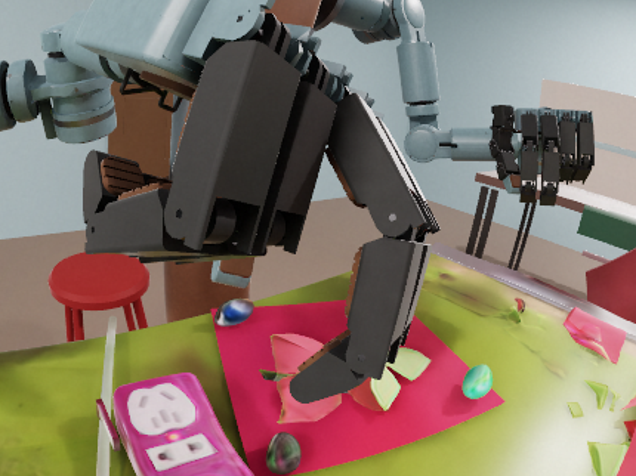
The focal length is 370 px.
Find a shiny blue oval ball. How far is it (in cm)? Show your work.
Location: (225, 317)
Edge pixels: (215, 312), (252, 312)
Apparent span = 252 − 215 = 37 px
Physical span ≈ 3.4 cm
Depth = focal length × physical span ÷ apparent span = 370 × 3.4 ÷ 37 = 34.0 cm
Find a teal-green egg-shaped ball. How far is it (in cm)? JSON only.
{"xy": [472, 389], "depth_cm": 22.8}
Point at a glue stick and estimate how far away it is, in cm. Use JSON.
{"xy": [108, 357], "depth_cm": 24.0}
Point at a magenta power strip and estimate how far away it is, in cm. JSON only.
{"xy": [166, 447], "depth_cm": 15.3}
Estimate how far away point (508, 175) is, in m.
0.431
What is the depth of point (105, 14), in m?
0.119
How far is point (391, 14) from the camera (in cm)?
68.0
